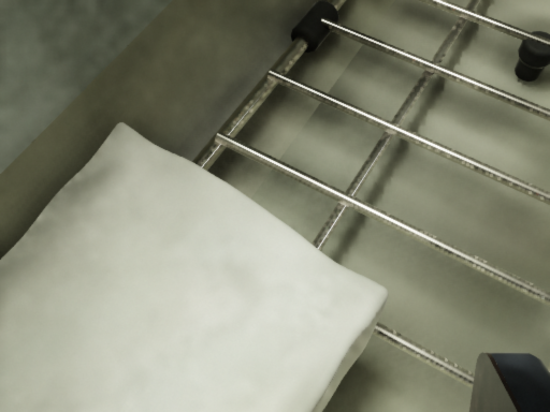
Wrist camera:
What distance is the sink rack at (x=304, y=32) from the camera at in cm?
19.0 cm.
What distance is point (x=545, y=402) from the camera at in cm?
6.6 cm.
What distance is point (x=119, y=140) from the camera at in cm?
14.1 cm.
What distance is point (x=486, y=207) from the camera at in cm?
17.8 cm.
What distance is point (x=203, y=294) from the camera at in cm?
12.0 cm.
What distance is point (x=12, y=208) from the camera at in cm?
13.9 cm.
